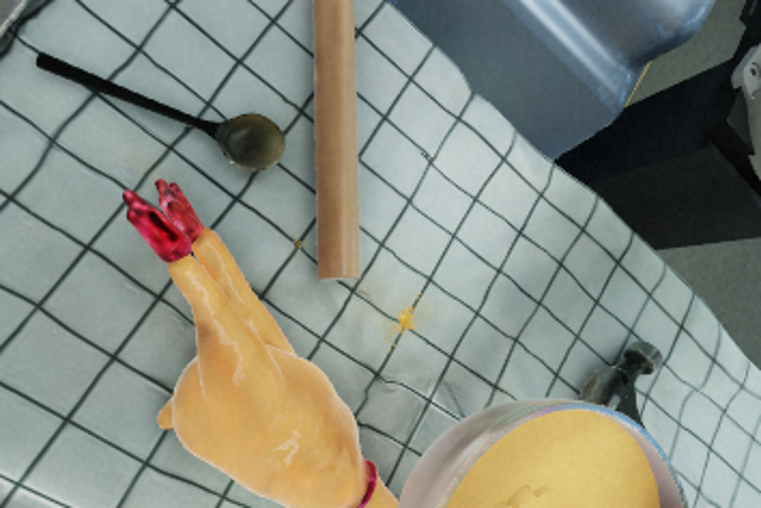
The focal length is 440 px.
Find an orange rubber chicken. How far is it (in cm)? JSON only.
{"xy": [254, 377], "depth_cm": 19.3}
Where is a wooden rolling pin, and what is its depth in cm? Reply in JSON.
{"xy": [340, 31], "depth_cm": 27.5}
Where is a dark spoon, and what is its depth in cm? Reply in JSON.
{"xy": [263, 149], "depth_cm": 27.2}
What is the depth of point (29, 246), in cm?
23.0
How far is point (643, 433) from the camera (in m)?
0.155
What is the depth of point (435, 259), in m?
0.313
